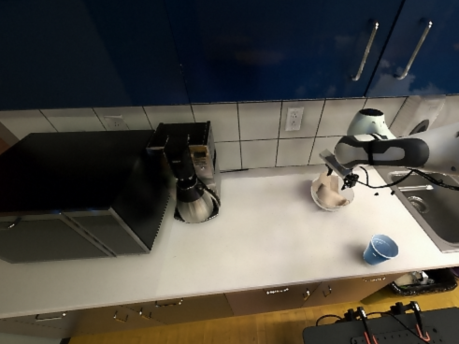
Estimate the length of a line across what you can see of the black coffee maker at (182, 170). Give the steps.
Real size ≈ 25.7 cm
Edge pixels: (159, 175), (218, 164)
Apparent size = √((218 − 159)² + (175 − 164)²) = 60 px
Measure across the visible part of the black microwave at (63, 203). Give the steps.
Real size ≈ 50.7 cm
Edge pixels: (60, 131), (66, 260)
Apparent size = √((66 − 60)² + (260 − 131)²) = 129 px
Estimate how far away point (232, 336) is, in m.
1.24
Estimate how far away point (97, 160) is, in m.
0.66
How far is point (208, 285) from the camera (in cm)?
68.1
